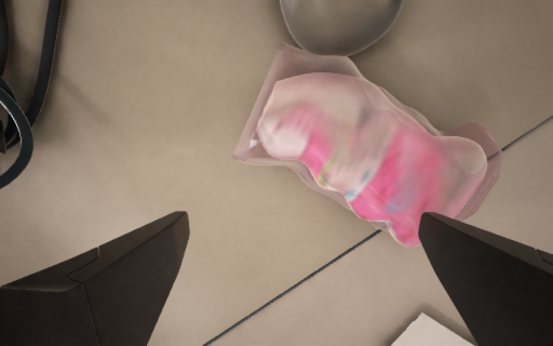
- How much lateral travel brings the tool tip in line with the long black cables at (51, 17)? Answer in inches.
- left: 5.1 inches
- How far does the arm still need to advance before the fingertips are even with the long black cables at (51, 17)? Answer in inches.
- 3.0 inches
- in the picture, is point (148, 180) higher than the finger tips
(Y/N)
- Y
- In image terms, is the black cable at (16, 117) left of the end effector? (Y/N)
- Y
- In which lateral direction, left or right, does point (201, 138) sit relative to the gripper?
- left
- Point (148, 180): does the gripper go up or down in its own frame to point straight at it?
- down
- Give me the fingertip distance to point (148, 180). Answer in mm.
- 121 millimetres
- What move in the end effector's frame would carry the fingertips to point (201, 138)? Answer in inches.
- left: 2.3 inches, up: 0.6 inches, forward: 3.2 inches
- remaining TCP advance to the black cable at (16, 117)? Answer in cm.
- 5.2 centimetres
